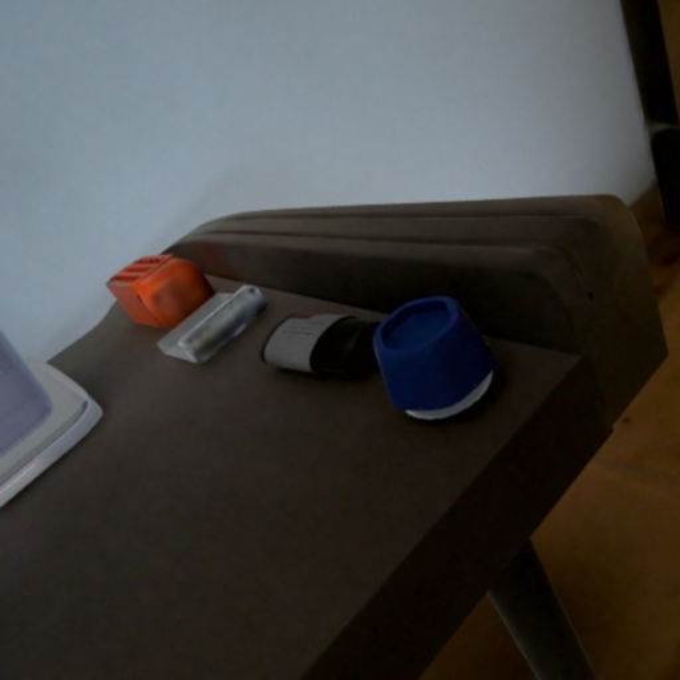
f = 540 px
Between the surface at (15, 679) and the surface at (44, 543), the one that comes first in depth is the surface at (15, 679).
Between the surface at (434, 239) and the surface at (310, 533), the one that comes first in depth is the surface at (310, 533).
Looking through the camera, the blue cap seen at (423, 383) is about 137 millimetres away.
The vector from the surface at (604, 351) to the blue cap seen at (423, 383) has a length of 54 millimetres.
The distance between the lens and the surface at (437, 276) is 171 millimetres.
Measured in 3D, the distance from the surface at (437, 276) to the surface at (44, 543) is 169 millimetres.
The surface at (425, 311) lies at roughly 152 millimetres from the camera.
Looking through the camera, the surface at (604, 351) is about 150 millimetres away.
